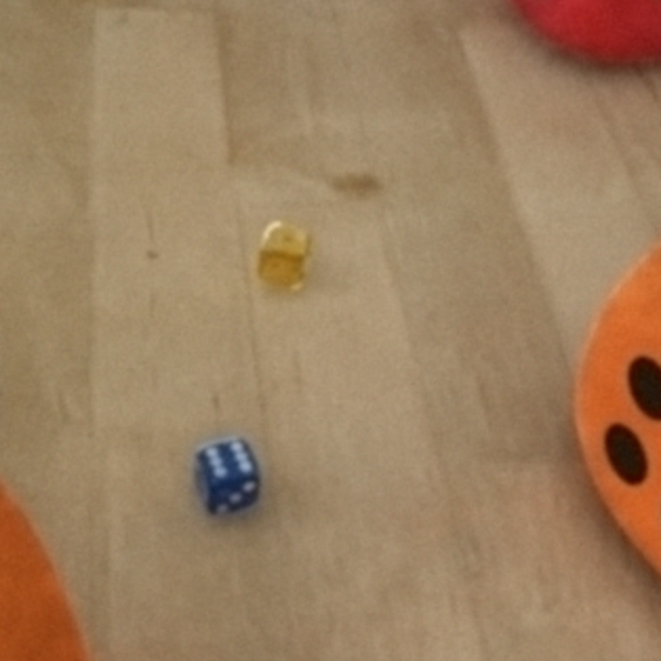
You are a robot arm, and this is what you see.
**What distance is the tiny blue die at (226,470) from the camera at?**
Roughly 0.360 m.

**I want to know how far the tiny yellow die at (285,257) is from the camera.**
Roughly 0.423 m.

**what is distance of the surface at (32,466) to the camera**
Roughly 0.372 m.

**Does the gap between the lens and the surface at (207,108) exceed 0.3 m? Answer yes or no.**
Yes.

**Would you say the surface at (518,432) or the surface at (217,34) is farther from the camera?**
The surface at (217,34).

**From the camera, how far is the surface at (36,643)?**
Roughly 0.244 m.

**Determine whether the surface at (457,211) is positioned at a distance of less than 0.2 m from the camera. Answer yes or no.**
No.

